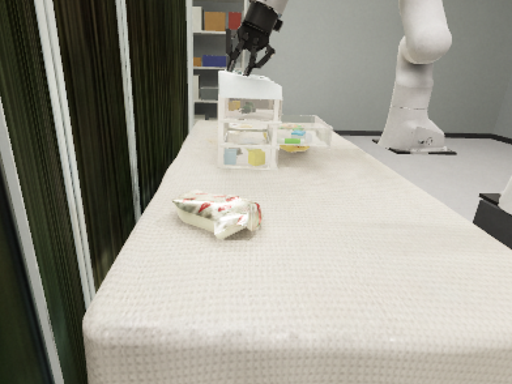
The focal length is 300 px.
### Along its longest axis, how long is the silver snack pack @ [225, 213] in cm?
14.5 cm.

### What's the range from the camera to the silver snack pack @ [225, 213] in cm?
46.1 cm.

